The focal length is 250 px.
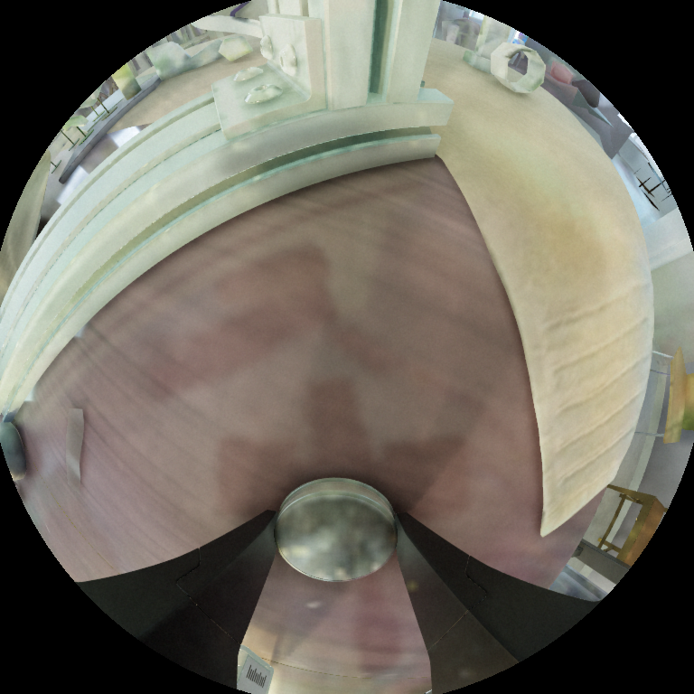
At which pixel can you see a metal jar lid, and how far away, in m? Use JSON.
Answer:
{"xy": [344, 531], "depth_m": 0.066}

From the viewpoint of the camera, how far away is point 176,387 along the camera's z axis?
0.085 metres

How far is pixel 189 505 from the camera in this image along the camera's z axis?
0.078 metres

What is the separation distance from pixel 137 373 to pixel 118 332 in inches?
1.07

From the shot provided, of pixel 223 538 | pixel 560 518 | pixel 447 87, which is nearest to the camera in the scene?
pixel 223 538

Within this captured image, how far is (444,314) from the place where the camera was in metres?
0.090

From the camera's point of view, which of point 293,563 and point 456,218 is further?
point 456,218

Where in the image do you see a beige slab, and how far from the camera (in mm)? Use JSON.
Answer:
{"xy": [543, 213], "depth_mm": 97}

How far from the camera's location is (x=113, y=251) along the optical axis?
0.066 m

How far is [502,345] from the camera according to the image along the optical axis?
0.089 meters

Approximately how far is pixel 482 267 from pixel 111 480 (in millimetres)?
217

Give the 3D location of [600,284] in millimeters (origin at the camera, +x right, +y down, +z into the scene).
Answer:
(152, -38, 89)

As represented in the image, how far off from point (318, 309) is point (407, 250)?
4.3 centimetres

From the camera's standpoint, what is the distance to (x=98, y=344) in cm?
8.7

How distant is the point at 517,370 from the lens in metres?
0.087

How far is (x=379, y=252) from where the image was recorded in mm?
93

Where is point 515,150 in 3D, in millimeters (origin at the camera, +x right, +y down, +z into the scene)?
(118, -138, 106)

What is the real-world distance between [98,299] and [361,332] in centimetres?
13.6

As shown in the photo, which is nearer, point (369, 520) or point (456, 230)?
point (369, 520)
